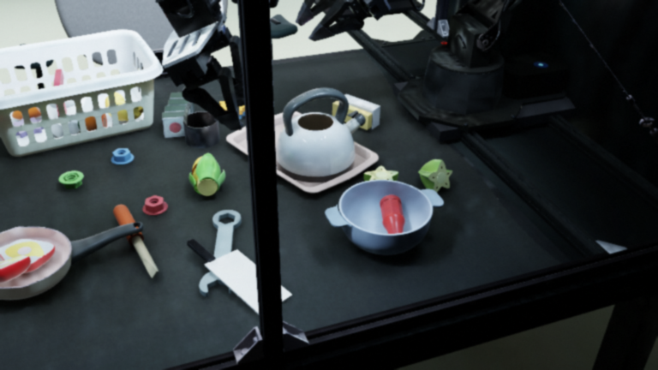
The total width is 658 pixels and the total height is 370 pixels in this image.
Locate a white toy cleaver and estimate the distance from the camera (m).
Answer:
(230, 266), 0.817 m

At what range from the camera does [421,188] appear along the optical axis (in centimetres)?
98.1

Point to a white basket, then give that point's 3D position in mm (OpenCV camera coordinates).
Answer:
[38, 99], at (-423, -124, 974)

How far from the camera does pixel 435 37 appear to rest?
145.7 cm

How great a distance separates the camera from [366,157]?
3.413ft

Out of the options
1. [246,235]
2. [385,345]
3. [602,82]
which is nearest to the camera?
[385,345]

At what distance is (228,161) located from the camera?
103.6cm

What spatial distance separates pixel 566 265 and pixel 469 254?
118 millimetres

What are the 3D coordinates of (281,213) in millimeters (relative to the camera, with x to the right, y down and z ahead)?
(-66, 40, 926)

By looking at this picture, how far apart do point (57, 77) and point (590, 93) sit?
2.840 feet

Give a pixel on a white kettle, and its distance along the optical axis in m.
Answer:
(319,155), 0.966 m

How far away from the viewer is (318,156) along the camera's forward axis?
3.171ft

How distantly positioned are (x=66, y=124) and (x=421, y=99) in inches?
22.86

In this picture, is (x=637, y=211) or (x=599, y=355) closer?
(x=637, y=211)

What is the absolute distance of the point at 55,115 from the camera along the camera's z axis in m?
1.086

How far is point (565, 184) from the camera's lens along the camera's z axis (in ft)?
3.273

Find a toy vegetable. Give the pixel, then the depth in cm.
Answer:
[206, 165], 94.6 cm

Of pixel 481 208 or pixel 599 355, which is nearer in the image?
pixel 481 208

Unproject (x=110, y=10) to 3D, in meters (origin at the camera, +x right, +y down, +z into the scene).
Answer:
(-0.580, -0.464, 1.775)

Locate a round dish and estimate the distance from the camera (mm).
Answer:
(366, 215), 905 mm

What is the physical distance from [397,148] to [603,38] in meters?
0.358

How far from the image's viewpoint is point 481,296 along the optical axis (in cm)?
76.9
